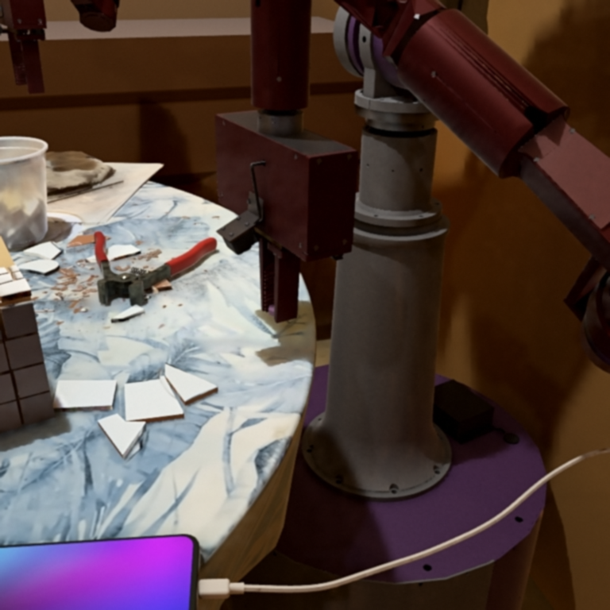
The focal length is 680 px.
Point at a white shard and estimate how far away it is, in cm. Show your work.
Location: (51, 249)
Opposite edges: (24, 250), (63, 250)
Size in the image = 63 - 24 = 39 px
Physical size: about 4.6 cm
Depth = focal length * physical size / size in the image = 680 * 4.6 / 39 = 80.2 cm
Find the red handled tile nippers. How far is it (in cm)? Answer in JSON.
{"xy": [140, 282], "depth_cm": 71.2}
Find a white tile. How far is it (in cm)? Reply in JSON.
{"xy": [129, 435], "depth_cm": 51.4}
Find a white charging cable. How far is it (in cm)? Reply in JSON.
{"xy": [218, 585], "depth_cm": 39.1}
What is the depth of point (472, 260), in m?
1.380
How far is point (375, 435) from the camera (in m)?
1.048
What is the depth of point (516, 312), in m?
1.247
